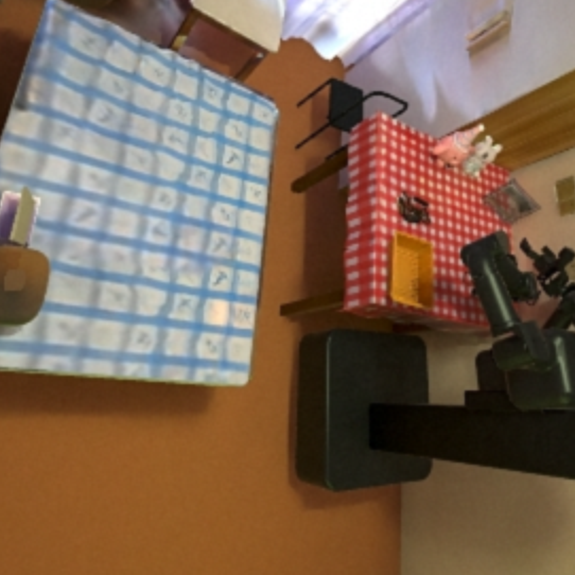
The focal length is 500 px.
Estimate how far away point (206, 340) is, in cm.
158.4
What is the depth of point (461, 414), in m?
1.69
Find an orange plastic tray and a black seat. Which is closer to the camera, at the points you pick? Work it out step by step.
Orange plastic tray: at (419, 253), depth ≈ 190.2 cm
Black seat: at (340, 105), depth ≈ 243.4 cm
Depths: 190.2 < 243.4
Answer: orange plastic tray
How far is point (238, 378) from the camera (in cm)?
161.2
